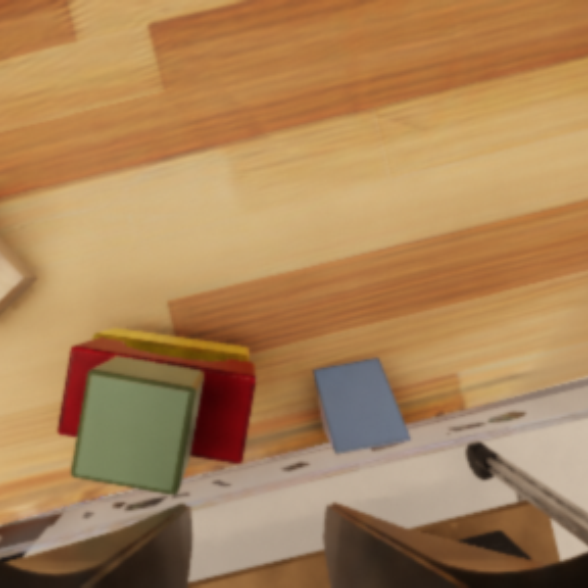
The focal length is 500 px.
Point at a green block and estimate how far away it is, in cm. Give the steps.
Location: (154, 429)
Edge pixels: (126, 485), (148, 361)
Size in the image = sqrt((148 - 126)**2 + (485 - 361)**2) = 126 px
Actual size ~ 3.5 cm
Distance from the camera = focal length * actual size / size in the image = 500 * 3.5 / 126 = 13.9 cm
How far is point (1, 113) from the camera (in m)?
0.22
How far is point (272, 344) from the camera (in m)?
0.22
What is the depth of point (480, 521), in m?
0.59
